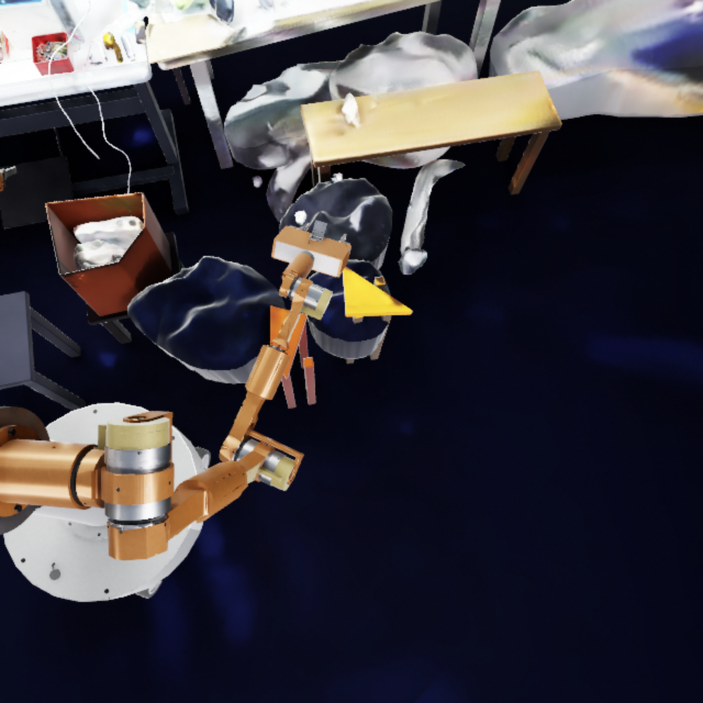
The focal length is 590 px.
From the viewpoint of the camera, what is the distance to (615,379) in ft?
7.089

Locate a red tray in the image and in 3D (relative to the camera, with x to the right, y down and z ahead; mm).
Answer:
(36, 40), at (-862, -852, 1624)

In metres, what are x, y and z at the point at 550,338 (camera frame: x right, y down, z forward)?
(0.742, -0.047, 2.206)

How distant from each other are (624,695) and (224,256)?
6.583 feet

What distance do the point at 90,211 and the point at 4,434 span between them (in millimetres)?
1181

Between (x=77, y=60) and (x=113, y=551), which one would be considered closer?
(x=113, y=551)

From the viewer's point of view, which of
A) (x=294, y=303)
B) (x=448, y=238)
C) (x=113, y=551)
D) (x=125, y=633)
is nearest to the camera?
(x=113, y=551)

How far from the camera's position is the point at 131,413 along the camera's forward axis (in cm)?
174.4

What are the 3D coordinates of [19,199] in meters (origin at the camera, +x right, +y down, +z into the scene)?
(-1.259, -0.577, 2.248)

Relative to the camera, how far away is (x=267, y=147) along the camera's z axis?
2184mm

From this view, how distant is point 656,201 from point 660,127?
37.2 centimetres

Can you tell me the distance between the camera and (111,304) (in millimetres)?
1857

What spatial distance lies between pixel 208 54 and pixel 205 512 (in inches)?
54.05

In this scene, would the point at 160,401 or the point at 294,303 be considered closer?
the point at 294,303

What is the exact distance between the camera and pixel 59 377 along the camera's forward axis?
6.950ft

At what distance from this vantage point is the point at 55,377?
6.948 ft

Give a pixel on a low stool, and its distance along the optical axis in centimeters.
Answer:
(109, 320), 191.9 centimeters

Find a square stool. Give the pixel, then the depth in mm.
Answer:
(14, 308), 1729 mm

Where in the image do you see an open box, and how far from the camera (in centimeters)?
(119, 291), 179.9 centimeters

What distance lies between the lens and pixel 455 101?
2.009m

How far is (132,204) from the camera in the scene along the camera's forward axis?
1774mm
